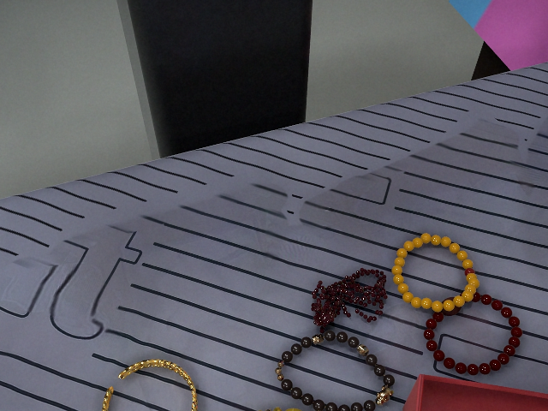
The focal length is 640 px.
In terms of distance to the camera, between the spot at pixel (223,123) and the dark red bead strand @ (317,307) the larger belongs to the spot at pixel (223,123).
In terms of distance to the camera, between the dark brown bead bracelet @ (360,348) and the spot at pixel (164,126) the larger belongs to the spot at pixel (164,126).
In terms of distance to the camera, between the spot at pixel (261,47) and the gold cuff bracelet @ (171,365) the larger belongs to the spot at pixel (261,47).
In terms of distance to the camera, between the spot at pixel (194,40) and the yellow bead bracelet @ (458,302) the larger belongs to the spot at pixel (194,40).
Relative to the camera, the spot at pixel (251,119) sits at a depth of 25.2 inches.
